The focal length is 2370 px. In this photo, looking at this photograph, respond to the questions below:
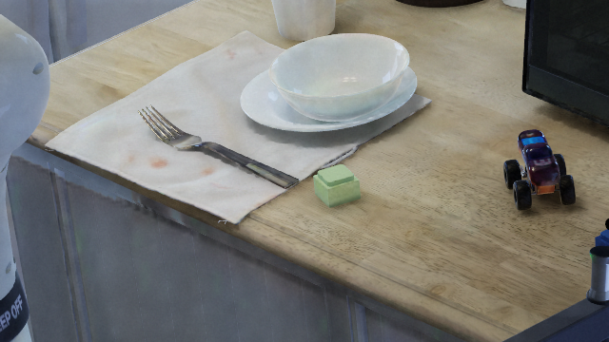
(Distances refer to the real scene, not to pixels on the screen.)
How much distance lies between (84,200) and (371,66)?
0.321m

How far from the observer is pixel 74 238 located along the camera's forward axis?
95.52 inches

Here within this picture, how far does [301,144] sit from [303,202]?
110 mm

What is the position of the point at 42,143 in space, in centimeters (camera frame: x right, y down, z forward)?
(-25.7, -2.7, 232.9)

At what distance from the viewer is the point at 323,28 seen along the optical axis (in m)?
2.459

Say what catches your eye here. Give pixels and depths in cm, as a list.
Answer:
- fork [243, 160]: 221.4 cm
- purple monster truck toy [541, 164]: 208.5 cm
- white bowl [315, 81]: 233.5 cm
- light green toy block [336, 185]: 213.2 cm

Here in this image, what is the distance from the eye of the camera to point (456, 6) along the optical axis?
2.503 metres

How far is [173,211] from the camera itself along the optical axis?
2248 millimetres

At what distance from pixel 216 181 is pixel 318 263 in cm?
17.2

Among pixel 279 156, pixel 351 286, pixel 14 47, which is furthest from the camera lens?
pixel 279 156

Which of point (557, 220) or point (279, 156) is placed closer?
point (557, 220)

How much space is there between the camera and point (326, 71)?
2341mm

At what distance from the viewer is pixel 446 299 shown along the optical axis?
1978 mm

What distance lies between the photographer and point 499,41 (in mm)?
2418

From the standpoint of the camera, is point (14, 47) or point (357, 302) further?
point (357, 302)

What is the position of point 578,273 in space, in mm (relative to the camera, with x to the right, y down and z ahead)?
(230, 86, 1996)

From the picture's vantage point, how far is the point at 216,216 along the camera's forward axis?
2.156 m

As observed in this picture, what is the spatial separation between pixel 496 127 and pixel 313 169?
7.27 inches
